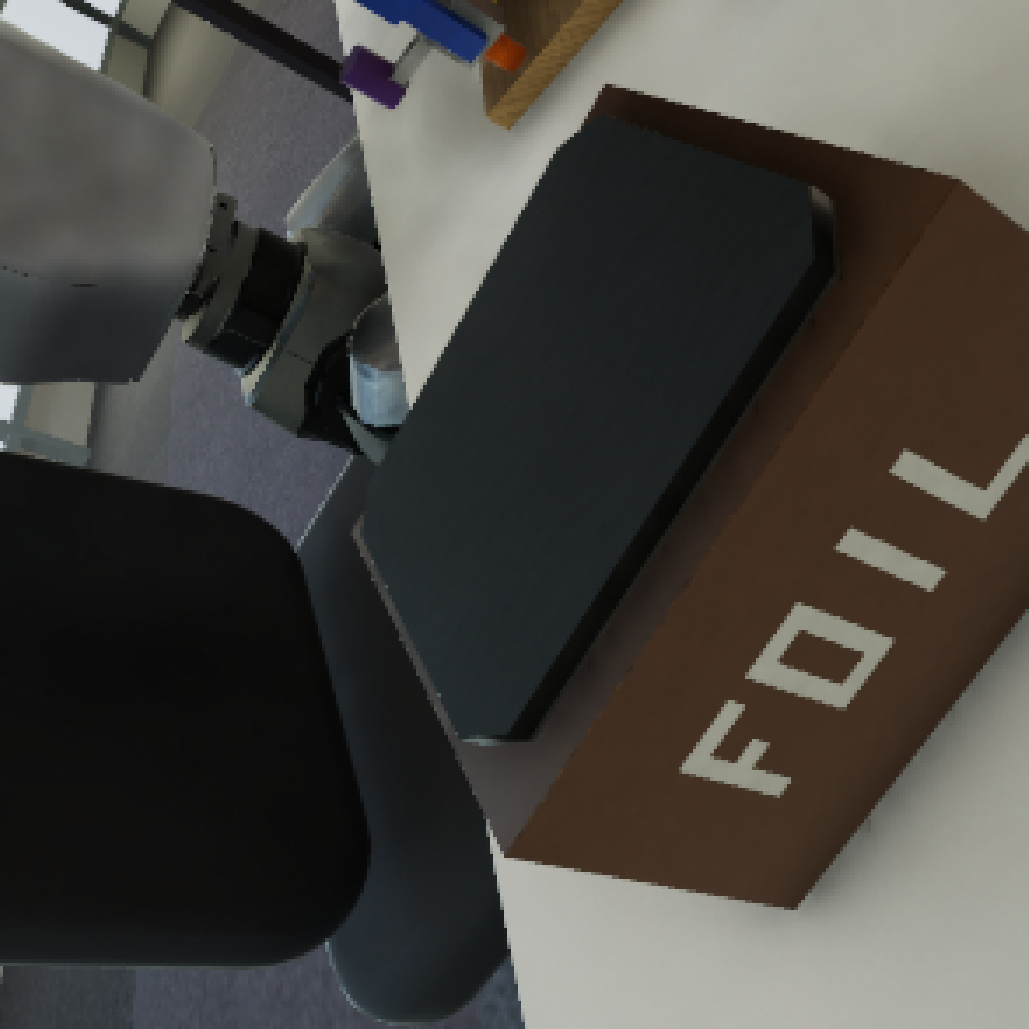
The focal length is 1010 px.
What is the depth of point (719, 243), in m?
0.170
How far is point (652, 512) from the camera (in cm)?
16.1
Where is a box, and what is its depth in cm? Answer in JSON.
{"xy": [978, 446], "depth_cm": 16.4}
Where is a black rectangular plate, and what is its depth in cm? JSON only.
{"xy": [568, 477], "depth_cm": 18.2}
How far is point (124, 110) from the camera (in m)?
0.564
